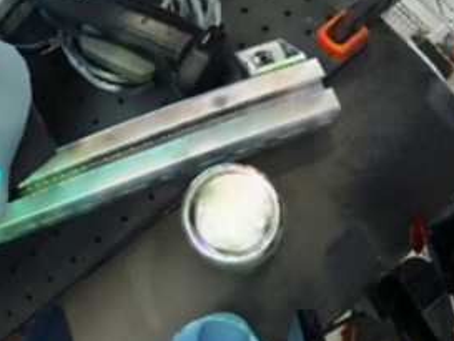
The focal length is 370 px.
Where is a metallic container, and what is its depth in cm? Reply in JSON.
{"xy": [235, 235], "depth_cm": 19.4}
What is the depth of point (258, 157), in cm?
27.2
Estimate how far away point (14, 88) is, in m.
0.23
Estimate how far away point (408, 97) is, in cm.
27.0
